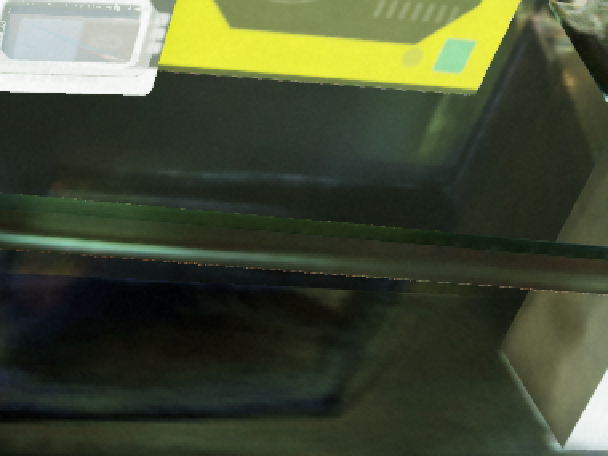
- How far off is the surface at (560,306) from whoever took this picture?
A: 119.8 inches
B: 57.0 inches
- B
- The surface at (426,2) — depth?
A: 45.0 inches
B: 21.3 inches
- A
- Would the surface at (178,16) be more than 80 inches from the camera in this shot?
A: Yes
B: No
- B
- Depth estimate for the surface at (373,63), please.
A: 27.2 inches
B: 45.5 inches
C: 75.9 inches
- B
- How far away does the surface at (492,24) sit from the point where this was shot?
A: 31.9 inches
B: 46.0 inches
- B
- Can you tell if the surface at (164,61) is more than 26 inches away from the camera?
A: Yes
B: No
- A
